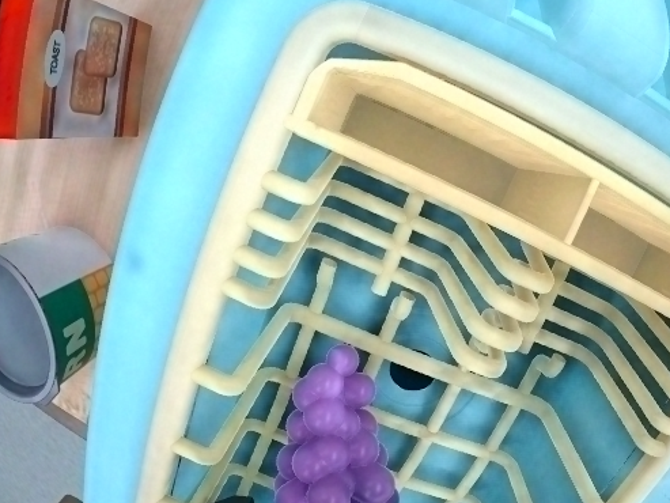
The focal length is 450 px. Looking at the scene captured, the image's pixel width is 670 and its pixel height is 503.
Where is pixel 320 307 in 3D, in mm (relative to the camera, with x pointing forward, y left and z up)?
(142, 5, -18)

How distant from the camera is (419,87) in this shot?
0.07 metres

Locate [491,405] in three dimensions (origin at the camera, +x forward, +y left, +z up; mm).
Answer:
(151, -57, -57)

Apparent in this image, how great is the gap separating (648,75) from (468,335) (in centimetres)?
10.3

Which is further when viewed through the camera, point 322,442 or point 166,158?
point 322,442

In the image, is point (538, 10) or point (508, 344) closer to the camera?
point (538, 10)

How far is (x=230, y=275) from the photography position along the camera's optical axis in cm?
8.7

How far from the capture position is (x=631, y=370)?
0.10m

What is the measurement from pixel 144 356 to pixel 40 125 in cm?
7.8

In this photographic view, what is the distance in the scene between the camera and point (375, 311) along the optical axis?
0.15 m

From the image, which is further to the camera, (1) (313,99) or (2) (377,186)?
(2) (377,186)

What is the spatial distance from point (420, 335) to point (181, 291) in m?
0.09

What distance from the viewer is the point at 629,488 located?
0.09m

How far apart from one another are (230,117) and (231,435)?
7.9 centimetres

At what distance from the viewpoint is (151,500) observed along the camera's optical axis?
0.10 meters

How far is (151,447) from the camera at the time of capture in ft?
0.33

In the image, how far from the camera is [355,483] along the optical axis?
0.392 ft
